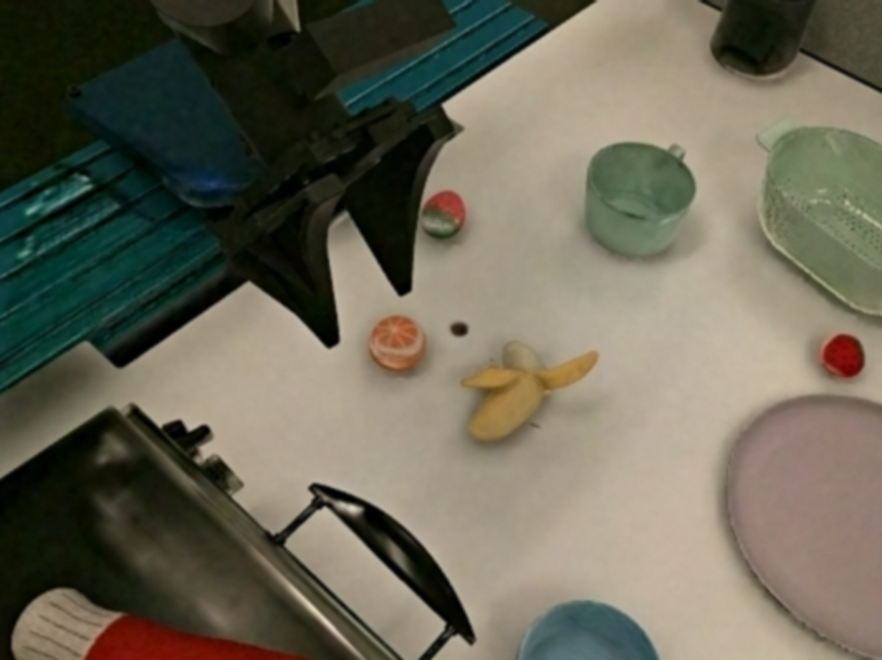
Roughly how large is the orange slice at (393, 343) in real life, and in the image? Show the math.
True size ≈ 5.6 cm
Endpoints: (369, 343), (426, 343)
Size in the image = 426 - 369 = 57 px
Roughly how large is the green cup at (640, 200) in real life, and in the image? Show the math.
True size ≈ 13.7 cm
Endpoints: (640, 142), (640, 257)
Size in the image = 257 - 142 = 115 px
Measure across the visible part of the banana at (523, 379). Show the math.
True size ≈ 6.1 cm
Endpoints: (503, 352), (540, 401)
Size in the image = √((540 - 503)² + (401 - 352)²) = 61 px
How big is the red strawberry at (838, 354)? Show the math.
True size ≈ 4.6 cm
Endpoints: (819, 354), (865, 354)
Size in the image = 865 - 819 = 46 px
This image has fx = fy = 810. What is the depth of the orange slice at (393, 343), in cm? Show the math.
Distance = focal length · true size / size in the image = 810 · 5.6 / 57 = 79.6 cm
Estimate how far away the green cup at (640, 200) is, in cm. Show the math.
Distance = focal length · true size / size in the image = 810 · 13.7 / 115 = 96.5 cm
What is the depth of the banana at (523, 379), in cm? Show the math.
Distance = focal length · true size / size in the image = 810 · 6.1 / 61 = 81.0 cm
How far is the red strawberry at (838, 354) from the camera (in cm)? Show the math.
Distance = focal length · true size / size in the image = 810 · 4.6 / 46 = 81.0 cm
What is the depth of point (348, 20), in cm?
37.1
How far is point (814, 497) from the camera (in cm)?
78.4
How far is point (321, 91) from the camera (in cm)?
37.0
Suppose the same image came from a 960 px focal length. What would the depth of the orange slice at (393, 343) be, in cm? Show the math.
Distance = focal length · true size / size in the image = 960 · 5.6 / 57 = 94.3 cm
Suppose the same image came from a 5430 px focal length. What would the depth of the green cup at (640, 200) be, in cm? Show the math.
Distance = focal length · true size / size in the image = 5430 · 13.7 / 115 = 646.9 cm
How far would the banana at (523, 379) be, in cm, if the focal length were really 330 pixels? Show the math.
Distance = focal length · true size / size in the image = 330 · 6.1 / 61 = 33.0 cm
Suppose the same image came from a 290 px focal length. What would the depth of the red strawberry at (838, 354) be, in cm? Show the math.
Distance = focal length · true size / size in the image = 290 · 4.6 / 46 = 29.0 cm
